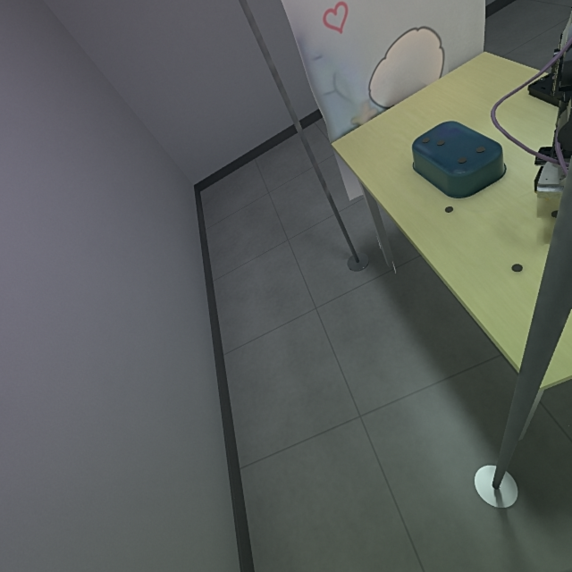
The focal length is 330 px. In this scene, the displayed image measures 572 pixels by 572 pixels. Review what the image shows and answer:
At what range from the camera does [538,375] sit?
313 mm

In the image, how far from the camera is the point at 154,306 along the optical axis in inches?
58.97

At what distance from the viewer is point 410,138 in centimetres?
106.9

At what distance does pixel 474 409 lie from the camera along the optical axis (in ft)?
4.019

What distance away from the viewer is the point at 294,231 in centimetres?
220.2

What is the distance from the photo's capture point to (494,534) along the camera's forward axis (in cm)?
102.4

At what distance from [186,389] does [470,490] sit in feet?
3.631

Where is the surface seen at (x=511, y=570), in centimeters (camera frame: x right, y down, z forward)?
(65.4, 82.5, 96.8)

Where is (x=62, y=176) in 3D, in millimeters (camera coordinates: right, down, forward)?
(-900, -440, 1341)

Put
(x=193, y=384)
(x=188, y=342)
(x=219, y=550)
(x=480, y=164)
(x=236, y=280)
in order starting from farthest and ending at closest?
(x=236, y=280), (x=188, y=342), (x=193, y=384), (x=219, y=550), (x=480, y=164)

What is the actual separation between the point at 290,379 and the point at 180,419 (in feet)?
1.785

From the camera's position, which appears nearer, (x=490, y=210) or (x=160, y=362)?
(x=490, y=210)

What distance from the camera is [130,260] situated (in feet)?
4.932

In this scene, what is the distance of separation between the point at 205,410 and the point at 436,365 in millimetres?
1004

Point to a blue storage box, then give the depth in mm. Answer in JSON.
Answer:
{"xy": [442, 168], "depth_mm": 840}

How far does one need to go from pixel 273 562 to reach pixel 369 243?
150.5 centimetres

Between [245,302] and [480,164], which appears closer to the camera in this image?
[480,164]

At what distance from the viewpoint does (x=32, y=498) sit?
0.716 m
